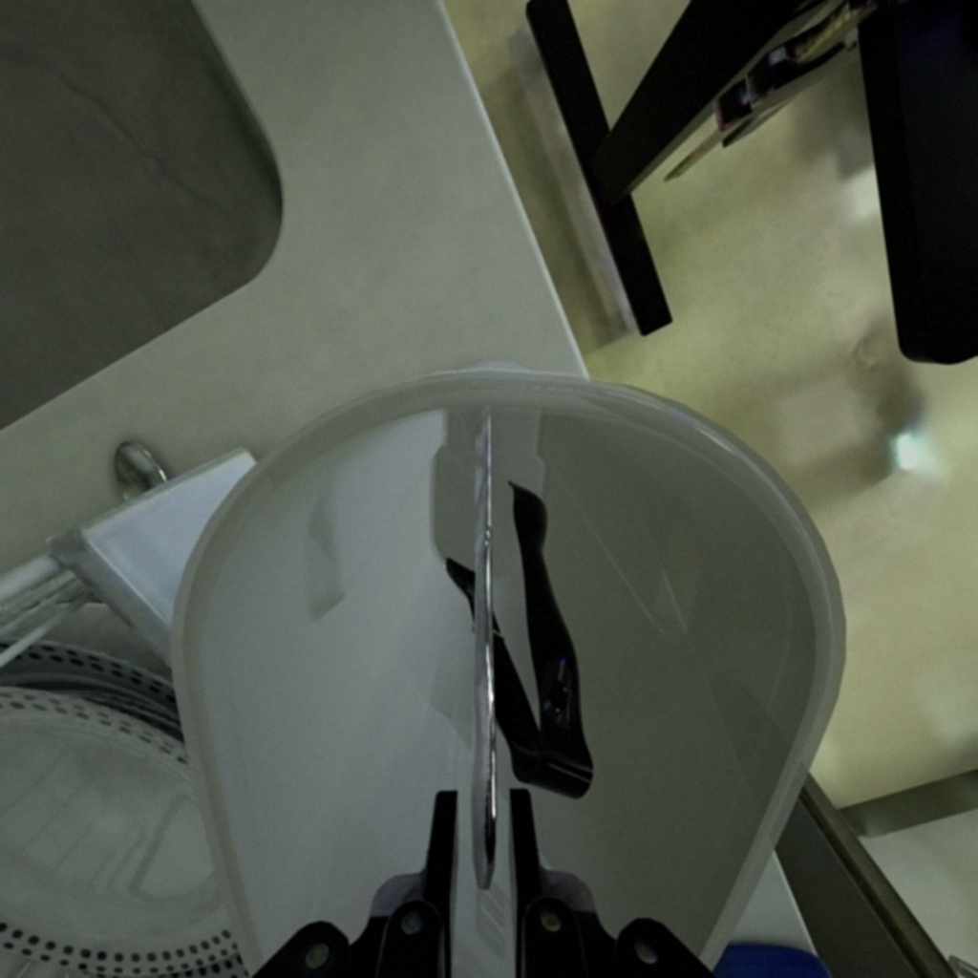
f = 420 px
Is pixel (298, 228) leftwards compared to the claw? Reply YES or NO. YES.
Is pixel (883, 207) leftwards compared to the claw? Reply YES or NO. NO.
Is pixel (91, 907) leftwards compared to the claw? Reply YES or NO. YES.
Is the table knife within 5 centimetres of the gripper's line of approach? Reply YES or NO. YES.
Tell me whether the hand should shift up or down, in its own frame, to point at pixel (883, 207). Up.
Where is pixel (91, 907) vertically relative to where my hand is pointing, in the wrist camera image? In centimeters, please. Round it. Down: 21 centimetres.
